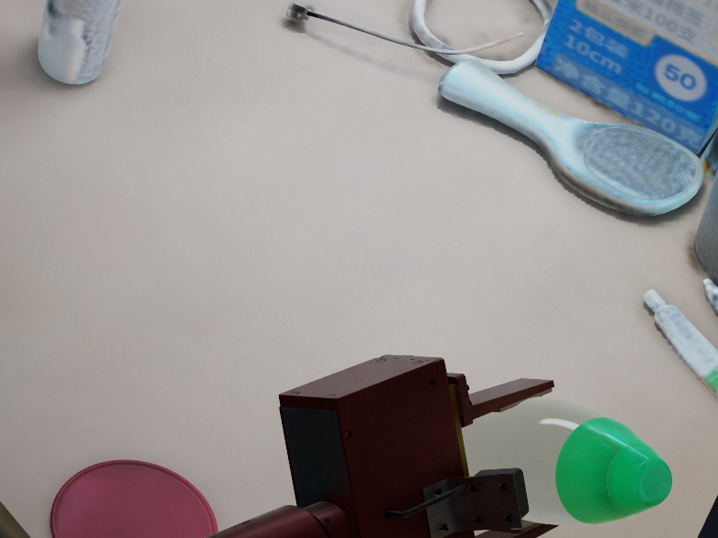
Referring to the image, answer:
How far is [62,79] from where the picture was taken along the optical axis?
202.2 centimetres

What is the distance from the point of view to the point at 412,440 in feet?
5.366

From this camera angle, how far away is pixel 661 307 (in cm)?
199.7

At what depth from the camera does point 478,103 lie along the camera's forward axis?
2.072 m

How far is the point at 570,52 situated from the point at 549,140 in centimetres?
6.9

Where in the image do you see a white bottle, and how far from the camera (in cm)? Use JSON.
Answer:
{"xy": [84, 32], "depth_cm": 199.0}

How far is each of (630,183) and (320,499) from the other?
0.485m

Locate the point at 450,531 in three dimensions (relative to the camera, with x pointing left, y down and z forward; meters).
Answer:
(-0.044, 0.128, 1.651)

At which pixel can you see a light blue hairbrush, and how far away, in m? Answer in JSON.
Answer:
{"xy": [619, 166], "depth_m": 2.053}

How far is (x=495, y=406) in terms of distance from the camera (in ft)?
5.534

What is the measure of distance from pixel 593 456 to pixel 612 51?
50.0 cm

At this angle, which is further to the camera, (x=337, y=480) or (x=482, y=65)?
(x=482, y=65)

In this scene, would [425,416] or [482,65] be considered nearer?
[425,416]

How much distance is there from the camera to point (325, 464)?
63.74 inches

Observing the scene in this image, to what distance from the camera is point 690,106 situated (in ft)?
6.828

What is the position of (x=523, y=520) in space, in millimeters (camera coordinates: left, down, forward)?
(-83, 127, 1717)

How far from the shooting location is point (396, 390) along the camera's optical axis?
162.7cm

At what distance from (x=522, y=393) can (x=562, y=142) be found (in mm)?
396

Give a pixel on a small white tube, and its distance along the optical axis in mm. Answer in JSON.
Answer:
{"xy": [701, 354], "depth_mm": 1982}

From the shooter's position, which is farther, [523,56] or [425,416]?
[523,56]

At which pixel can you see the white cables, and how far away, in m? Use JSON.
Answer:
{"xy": [447, 50], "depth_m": 2.085}
